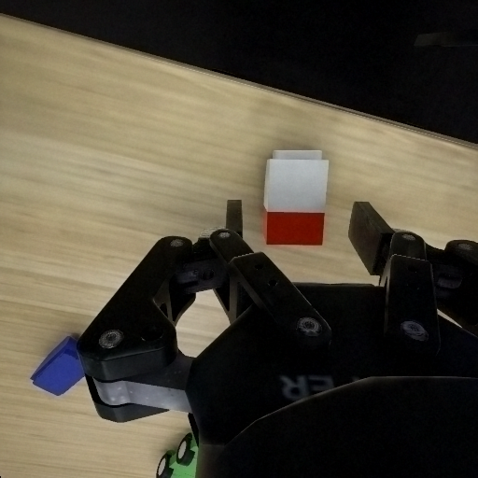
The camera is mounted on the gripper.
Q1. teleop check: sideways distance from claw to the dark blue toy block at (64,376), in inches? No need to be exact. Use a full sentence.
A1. The left/right gap between the gripper fingers and the dark blue toy block at (64,376) measures 7 inches to the left.

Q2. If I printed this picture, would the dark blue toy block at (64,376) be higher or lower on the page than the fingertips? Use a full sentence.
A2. The dark blue toy block at (64,376) is lower in the picture.

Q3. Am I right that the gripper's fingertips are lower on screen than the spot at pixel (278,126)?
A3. Yes.

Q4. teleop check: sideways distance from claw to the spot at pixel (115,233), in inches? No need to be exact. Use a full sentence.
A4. The left/right gap between the gripper fingers and the spot at pixel (115,233) measures 5 inches to the left.

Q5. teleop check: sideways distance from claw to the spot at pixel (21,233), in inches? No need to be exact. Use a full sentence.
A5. The left/right gap between the gripper fingers and the spot at pixel (21,233) measures 7 inches to the left.

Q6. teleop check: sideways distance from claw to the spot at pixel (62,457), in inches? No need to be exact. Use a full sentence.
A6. The left/right gap between the gripper fingers and the spot at pixel (62,457) measures 10 inches to the left.

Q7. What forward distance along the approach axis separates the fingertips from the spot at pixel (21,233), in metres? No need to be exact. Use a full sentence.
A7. Counting only the direction the gripper points, the spot at pixel (21,233) is ahead of the jaw tips by 0.03 metres.

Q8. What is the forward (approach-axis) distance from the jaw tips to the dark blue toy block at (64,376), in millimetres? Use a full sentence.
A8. Along where the gripper points, the separation between its tips and the dark blue toy block at (64,376) is 13 millimetres.

